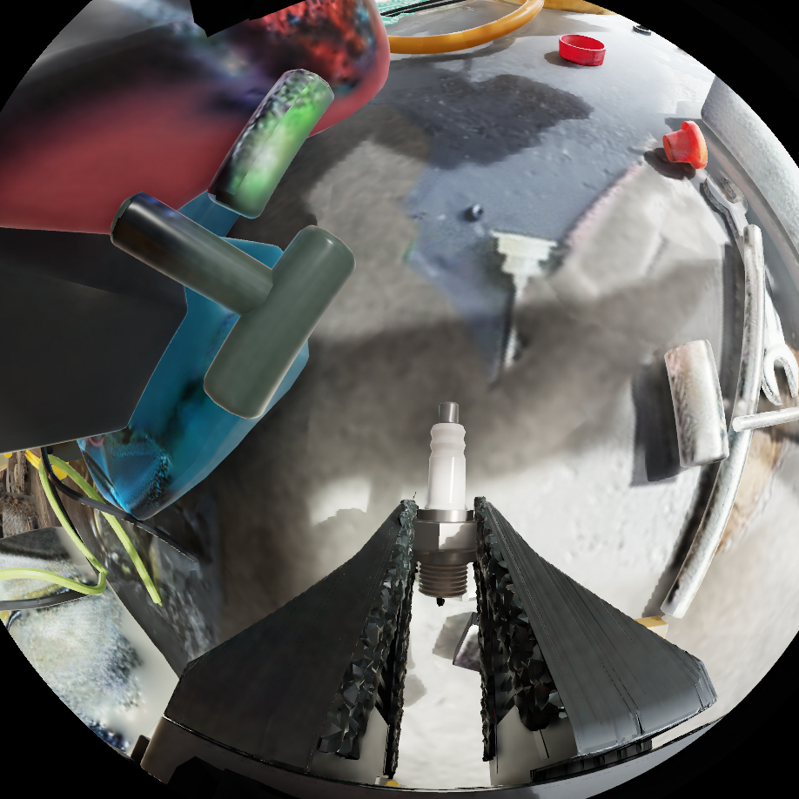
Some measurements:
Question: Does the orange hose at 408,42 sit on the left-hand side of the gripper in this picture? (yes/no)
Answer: Yes.

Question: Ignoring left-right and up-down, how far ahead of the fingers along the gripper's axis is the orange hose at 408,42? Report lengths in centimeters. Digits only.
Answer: 21.1

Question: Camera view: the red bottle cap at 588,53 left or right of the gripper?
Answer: right

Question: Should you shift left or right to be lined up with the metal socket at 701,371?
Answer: right

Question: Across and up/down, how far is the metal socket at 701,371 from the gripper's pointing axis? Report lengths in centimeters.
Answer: right 9.8 and up 3.8

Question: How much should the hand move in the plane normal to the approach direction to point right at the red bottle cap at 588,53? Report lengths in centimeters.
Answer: right 12.1 and up 25.8

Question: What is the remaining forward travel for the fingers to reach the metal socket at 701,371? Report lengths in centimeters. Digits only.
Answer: 2.3

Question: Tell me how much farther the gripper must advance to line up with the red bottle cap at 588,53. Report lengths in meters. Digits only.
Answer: 0.181

